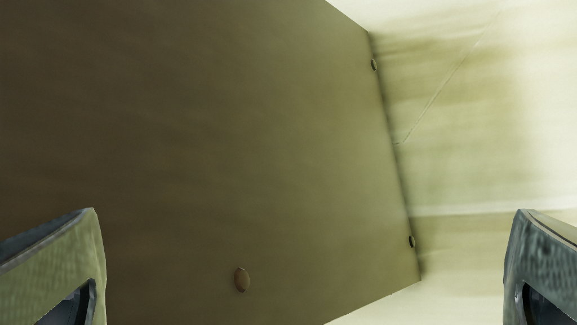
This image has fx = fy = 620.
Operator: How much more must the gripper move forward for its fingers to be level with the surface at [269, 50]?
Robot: About 8.7 inches, forward only.
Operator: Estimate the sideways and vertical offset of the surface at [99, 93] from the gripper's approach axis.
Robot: The gripper should go 2.4 inches left and 0.6 inches down.
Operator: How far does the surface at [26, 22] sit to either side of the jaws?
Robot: It comes to 3.0 inches left.
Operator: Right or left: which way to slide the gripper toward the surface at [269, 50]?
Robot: Left, judging by the image.
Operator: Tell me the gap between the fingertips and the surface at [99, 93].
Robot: That's about 4.6 inches.
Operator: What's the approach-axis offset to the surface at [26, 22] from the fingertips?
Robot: I'd say 3.5 inches.
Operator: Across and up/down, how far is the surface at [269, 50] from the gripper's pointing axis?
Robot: To center the surface at [269, 50] on the tool axis, the gripper moves 0.5 inches left and 1.7 inches down.
